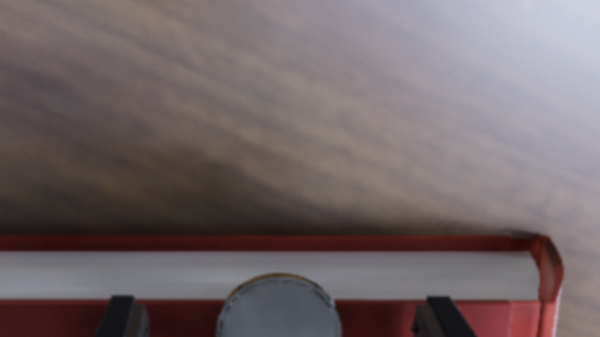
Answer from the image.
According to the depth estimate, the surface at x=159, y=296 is 0.177 meters from the camera.
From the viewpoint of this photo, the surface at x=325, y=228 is 0.205 meters away.
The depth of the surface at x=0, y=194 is 0.196 meters.
